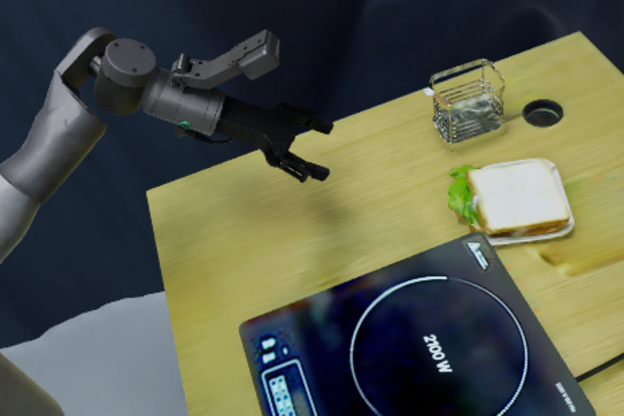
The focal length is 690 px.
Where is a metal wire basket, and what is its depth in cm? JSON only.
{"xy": [451, 132], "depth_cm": 105.4}
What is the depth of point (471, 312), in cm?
85.0
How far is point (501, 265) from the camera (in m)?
0.88
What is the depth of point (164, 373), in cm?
180.9
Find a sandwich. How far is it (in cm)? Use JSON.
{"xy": [486, 201], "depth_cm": 95.7}
